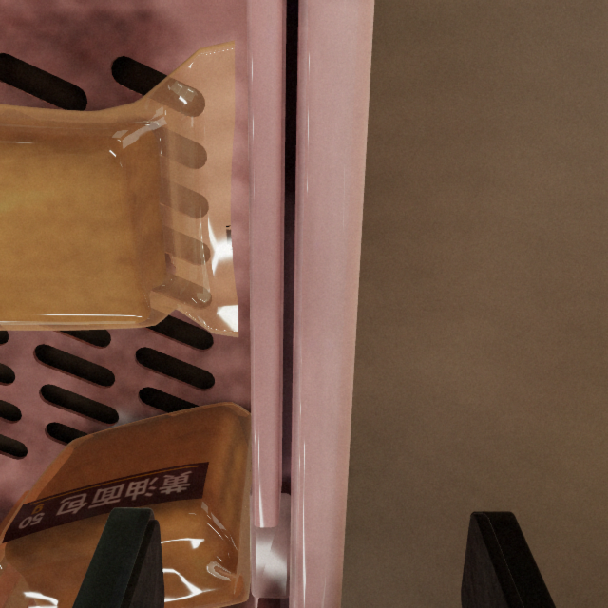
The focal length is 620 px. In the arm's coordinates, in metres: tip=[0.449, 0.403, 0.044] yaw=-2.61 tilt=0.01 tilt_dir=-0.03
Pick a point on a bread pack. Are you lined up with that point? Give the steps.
Bread pack: at (160, 235)
Going straight down, the gripper lands at: (312, 286)
Offset right in the image ≈ -0.048 m
Offset up in the image ≈ 0.032 m
Image right, in the arm's axes = (cos(yaw), sin(yaw)) = (cos(-2.61), sin(-2.61)) = (-0.862, -0.507)
Image up, in the arm's axes = (-sin(yaw), cos(yaw)) = (0.507, -0.862)
Move = offset right · image right + offset up · image up = -0.048 · (-0.862, -0.507) + 0.032 · (0.507, -0.862) = (0.058, -0.003) m
New position = tip + move = (0.449, 0.403) + (0.058, -0.003) = (0.507, 0.400) m
Distance to move = √(0.058² + (-0.003)²) = 0.058 m
Lined up (within 0.02 m)? 0.058 ≥ 0.02, so no
